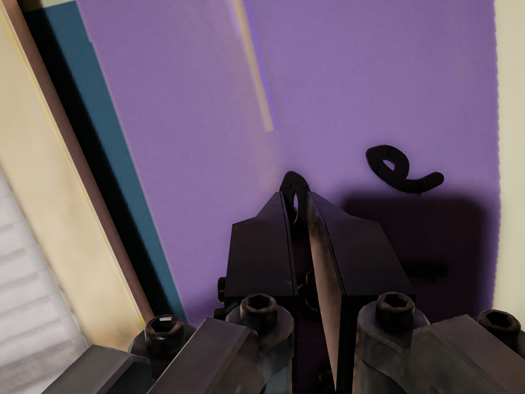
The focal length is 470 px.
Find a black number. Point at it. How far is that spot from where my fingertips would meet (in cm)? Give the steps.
Where the fingertips would meet: pixel (293, 198), depth ≈ 13.5 cm
Black number: pixel (373, 156), depth ≈ 13.1 cm
Forward = object depth - fingertip depth = 13.1 - 13.5 = -0.4 cm
Right of the fingertips ≈ 2.2 cm
Down from the fingertips ≈ -1.2 cm
Distance = sqrt(forward^2 + right^2 + down^2) = sqrt((-0.4)^2 + 2.2^2 + (-1.2)^2) = 2.5 cm
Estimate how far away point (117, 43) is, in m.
0.121
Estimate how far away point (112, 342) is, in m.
0.120
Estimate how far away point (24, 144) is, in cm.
10.6
